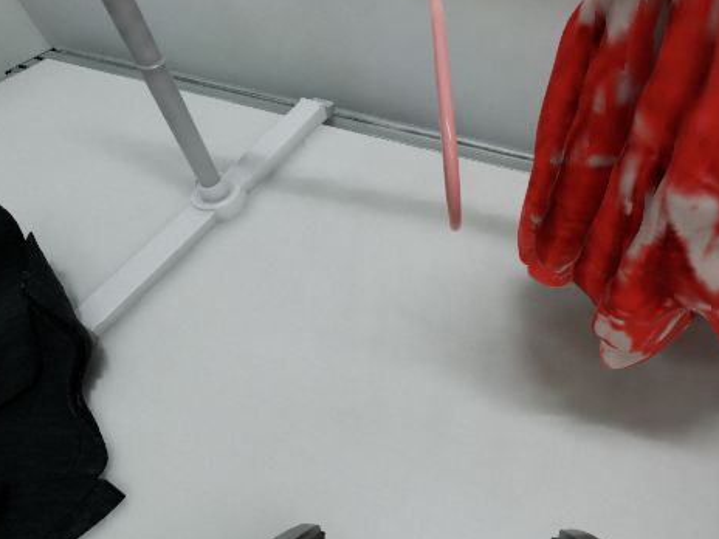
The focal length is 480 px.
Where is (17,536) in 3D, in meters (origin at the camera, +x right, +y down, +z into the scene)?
(-0.205, 0.165, 0.350)

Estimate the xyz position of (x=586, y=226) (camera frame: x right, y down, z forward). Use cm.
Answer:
(10.7, -2.0, 20.6)

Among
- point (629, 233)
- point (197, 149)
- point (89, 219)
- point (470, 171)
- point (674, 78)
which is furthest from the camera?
point (89, 219)

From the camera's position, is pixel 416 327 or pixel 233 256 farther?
pixel 233 256

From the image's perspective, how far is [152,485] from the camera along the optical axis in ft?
1.18

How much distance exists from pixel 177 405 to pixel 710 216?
37.6 cm

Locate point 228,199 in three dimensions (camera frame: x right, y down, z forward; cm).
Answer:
(-12.3, -7.2, 51.2)

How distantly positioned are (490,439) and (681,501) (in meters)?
0.12

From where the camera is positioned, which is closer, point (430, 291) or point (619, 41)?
point (619, 41)

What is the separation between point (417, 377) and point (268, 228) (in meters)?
0.23

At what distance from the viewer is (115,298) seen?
1.508 ft

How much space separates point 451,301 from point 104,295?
30.0 centimetres

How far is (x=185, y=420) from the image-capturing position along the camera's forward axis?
0.39m

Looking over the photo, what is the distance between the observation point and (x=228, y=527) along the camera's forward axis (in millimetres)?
330

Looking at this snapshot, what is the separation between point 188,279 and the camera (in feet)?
1.58

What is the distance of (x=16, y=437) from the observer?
0.40 metres

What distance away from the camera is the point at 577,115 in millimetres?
168

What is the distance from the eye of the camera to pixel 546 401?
1.080 ft

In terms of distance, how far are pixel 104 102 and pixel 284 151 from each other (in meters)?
0.32

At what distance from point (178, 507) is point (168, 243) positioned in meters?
0.24

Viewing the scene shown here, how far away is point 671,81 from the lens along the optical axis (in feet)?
0.40

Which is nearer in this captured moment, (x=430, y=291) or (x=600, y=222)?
(x=600, y=222)

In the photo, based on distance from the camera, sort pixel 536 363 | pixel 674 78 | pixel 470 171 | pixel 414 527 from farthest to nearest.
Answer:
pixel 470 171 > pixel 536 363 > pixel 414 527 > pixel 674 78
